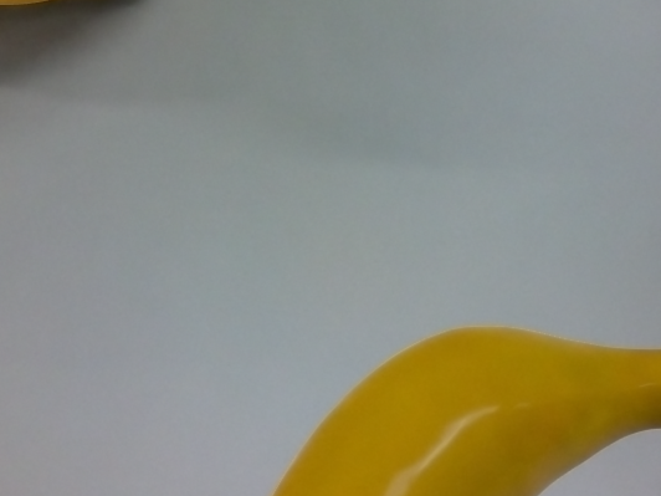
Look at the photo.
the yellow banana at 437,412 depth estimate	5.6 inches
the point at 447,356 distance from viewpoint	6.0 inches
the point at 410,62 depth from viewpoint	15.4 inches
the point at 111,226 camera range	13.1 inches
